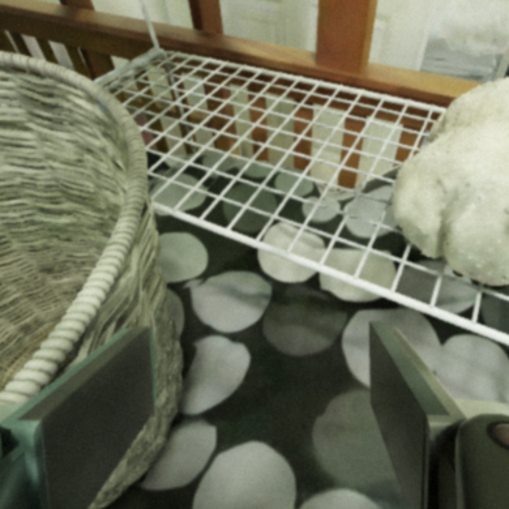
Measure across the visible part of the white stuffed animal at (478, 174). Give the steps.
Actual span ≈ 14.2 cm
Edge pixels: (450, 267), (508, 77)
Span in the image = √((508 − 450)² + (267 − 77)²) = 199 px
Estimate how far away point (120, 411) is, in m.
0.069
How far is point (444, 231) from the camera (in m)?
0.230
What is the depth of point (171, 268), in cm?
43.2
